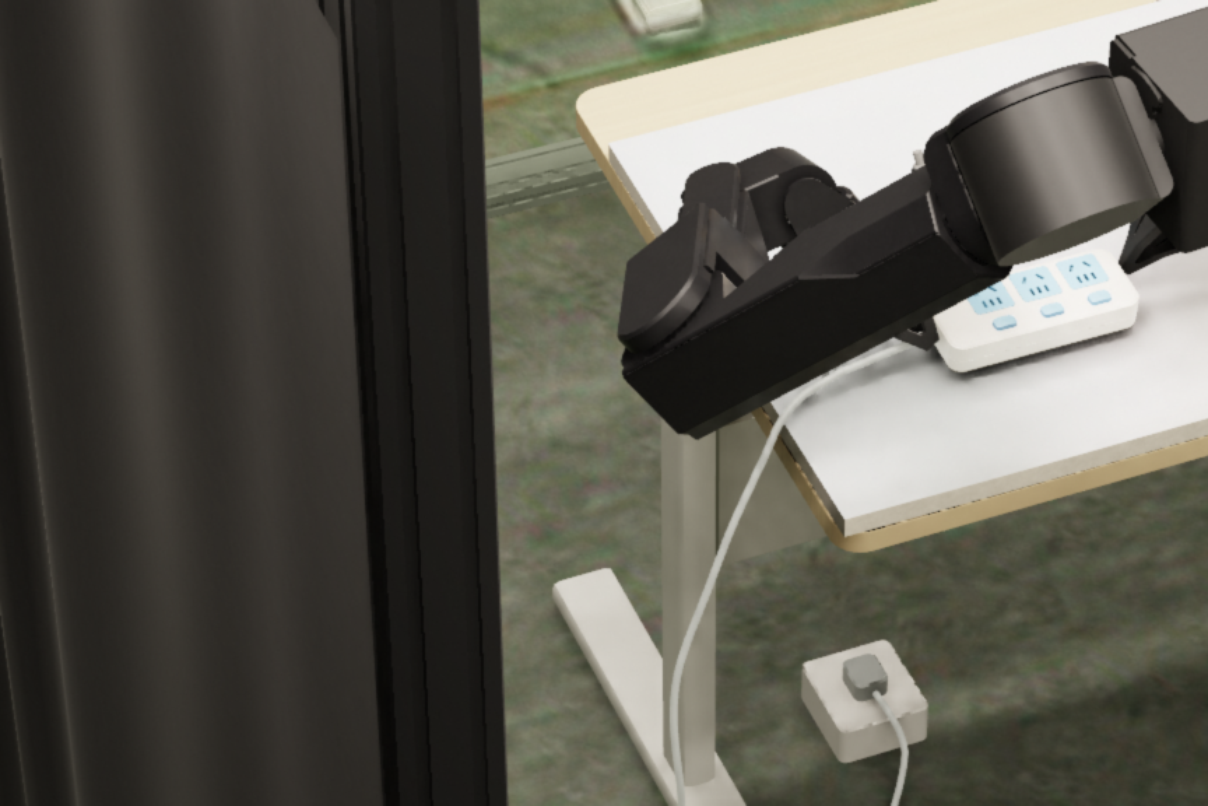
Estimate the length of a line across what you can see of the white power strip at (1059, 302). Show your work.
Physical span ~ 16.9 cm
Endpoints: (938, 335), (1131, 283)
Apparent span = sqrt((1131 - 938)**2 + (335 - 283)**2) = 200 px
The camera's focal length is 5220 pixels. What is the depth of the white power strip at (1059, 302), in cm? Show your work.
Distance = focal length * physical span / apparent span = 5220 * 16.9 / 200 = 441.1 cm
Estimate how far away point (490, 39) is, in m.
5.657
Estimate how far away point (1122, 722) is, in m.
4.891
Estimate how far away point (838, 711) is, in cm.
484.2
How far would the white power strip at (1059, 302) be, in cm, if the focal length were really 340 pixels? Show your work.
Distance = focal length * physical span / apparent span = 340 * 16.9 / 200 = 28.7 cm
